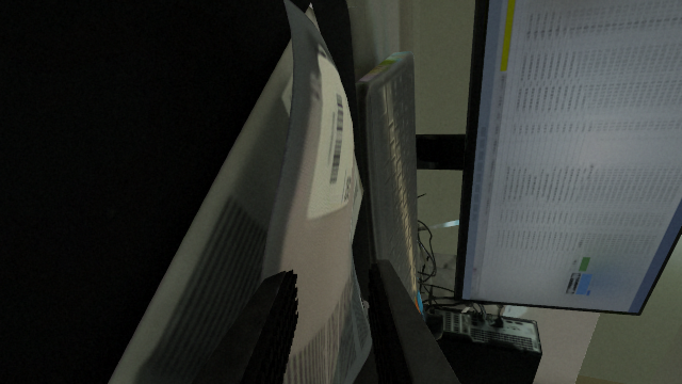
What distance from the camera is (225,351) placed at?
0.065 meters

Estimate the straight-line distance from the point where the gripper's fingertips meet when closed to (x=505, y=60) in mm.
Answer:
447

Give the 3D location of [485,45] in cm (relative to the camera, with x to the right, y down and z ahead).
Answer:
(19.2, -19.5, 43.8)

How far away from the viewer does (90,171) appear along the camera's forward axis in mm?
74

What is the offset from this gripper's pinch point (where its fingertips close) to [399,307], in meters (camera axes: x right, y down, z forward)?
(0.017, -0.006, -0.033)

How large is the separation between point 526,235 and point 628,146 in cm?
19.4

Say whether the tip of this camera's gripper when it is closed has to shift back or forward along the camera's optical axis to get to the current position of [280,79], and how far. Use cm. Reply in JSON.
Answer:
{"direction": "forward", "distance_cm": 2.6}

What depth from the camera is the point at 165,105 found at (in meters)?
0.093

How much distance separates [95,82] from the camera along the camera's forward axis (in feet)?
0.243

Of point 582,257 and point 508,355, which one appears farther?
point 508,355

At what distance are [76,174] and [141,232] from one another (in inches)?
0.86

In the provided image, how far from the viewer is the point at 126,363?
78mm

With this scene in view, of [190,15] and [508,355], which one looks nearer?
[190,15]

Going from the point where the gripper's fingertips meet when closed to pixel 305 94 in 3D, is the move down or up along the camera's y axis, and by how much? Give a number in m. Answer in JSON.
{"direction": "up", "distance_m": 0.064}

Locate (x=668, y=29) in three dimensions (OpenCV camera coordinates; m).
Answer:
(0.383, -0.190, 0.384)

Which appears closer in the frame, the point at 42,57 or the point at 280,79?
the point at 42,57

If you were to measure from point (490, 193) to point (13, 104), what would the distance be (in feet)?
1.887

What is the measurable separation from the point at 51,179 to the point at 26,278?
0.020 metres

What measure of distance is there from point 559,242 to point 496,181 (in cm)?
16.4

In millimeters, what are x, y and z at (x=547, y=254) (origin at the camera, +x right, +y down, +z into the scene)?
(364, 110, 581)

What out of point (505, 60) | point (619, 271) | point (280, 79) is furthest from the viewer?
point (619, 271)

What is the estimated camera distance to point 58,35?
2.63 inches

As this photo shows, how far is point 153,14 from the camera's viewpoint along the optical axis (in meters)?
0.088

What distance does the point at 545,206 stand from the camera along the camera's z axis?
21.07 inches

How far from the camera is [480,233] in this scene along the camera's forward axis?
59.0cm

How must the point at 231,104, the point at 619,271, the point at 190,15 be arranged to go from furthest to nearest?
the point at 619,271, the point at 231,104, the point at 190,15

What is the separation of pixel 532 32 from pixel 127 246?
496mm
